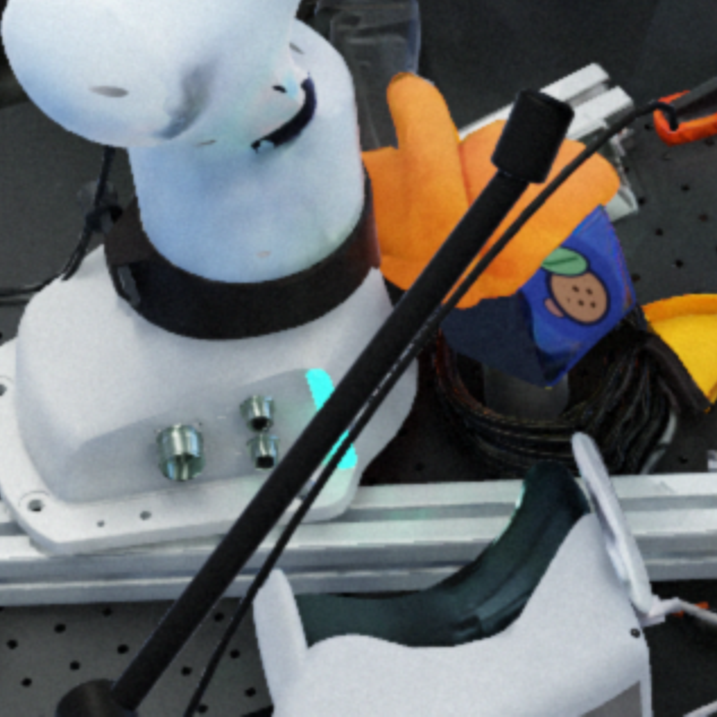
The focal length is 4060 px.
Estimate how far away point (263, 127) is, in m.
1.847
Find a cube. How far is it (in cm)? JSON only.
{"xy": [553, 329], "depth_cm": 201.4}
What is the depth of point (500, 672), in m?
1.871
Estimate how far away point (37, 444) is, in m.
2.022
